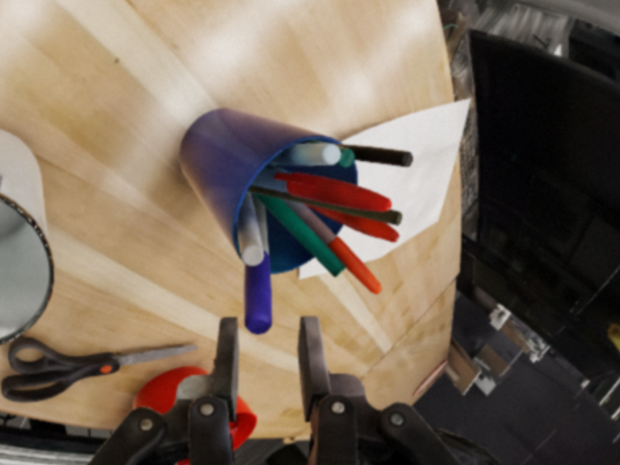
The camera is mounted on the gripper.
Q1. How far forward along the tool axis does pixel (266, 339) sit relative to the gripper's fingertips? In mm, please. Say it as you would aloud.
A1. one hundred ninety millimetres

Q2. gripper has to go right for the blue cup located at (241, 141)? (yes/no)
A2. no

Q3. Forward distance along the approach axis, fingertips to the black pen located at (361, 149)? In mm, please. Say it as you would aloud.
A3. forty-three millimetres

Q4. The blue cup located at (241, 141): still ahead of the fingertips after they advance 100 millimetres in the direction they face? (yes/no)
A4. no

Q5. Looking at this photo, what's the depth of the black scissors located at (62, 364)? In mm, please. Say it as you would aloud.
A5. two hundred fifty-six millimetres

